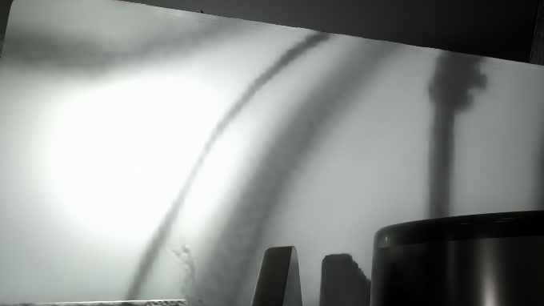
Q: How much left-right adjustment before the fingers are lined up with the point at <383, 8>? Answer in centimetres. Just the number. Count right as positive.
A: -1.9
Q: aligned with the point at <242, 252> within 4cm? Reply YES or NO.
A: NO
Q: Is the point at <132, 129> higher or lower than the gripper's aim point in the wrist camera, and by what distance? Answer in centimetres. Just the number. Count up as positive.
A: 2.2
Q: If I wanted my jaws lined up with the point at <132, 129>, how far would I slide sideways? Answer in centimetres. Just the number. Use signs: + is right.
A: -9.2
